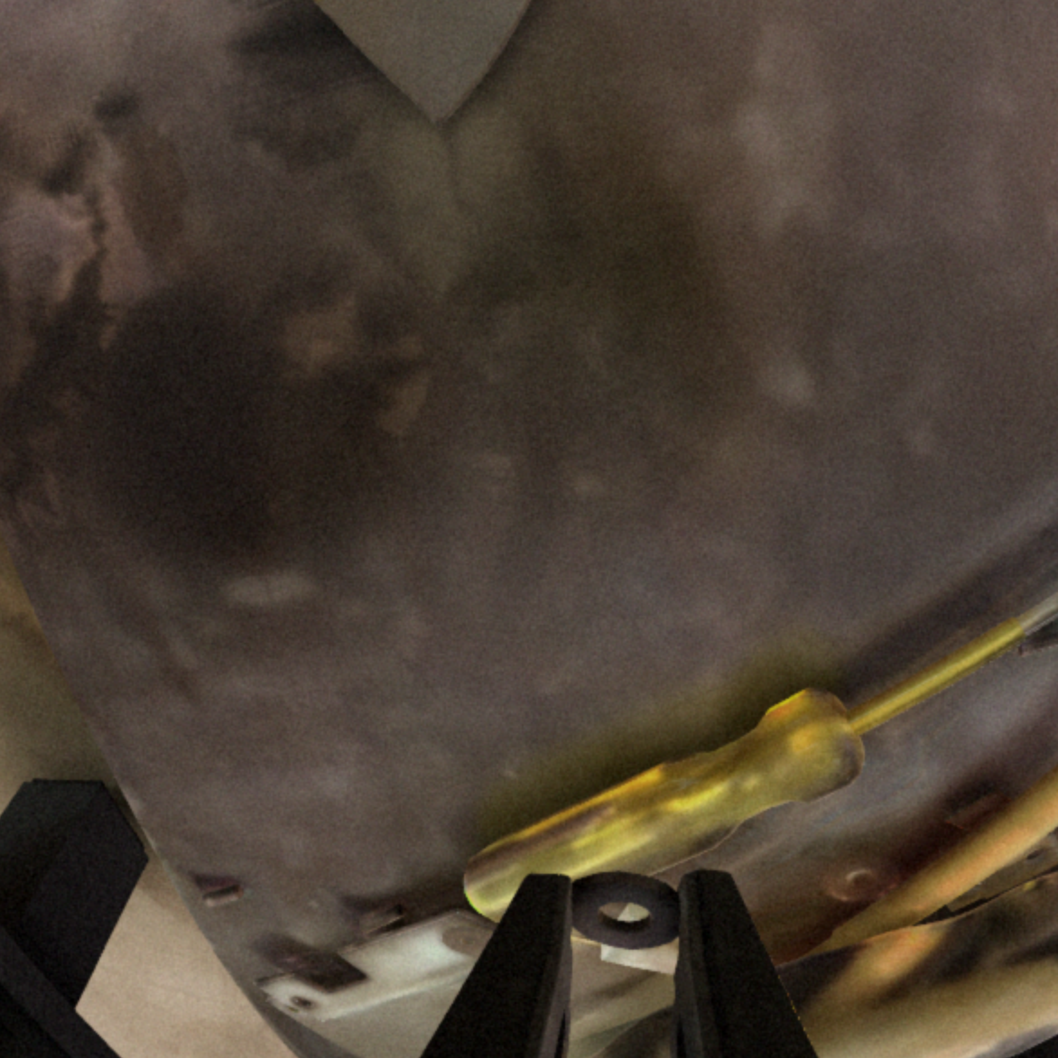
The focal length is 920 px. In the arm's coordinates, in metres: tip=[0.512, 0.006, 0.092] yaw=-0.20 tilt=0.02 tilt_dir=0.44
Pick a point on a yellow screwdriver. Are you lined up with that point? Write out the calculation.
Yellow screwdriver: pixel (607, 829)
Spot straight below the gripper: (627, 642)
Gap right in the picture: about -0.002 m
Gap up in the picture: about -0.029 m
Picture right, in the arm's axes = (cos(yaw), sin(yaw)) = (cos(-0.20), sin(-0.20)) = (0.980, -0.199)
Picture up, in the arm's axes = (-sin(yaw), cos(yaw)) = (0.199, 0.980)
Move = gap right * picture right + gap up * picture up = -0.002 * (0.980, -0.199) + (-0.029) * (0.199, 0.980) = (-0.008, -0.028) m
New position = tip + move = (0.512, 0.006) + (-0.008, -0.028) = (0.504, -0.022) m
Distance to move = sqrt((-0.008)^2 + (-0.028)^2) = 0.029 m
Lined up (within 0.02 m)? 0.029 >= 0.02, so no
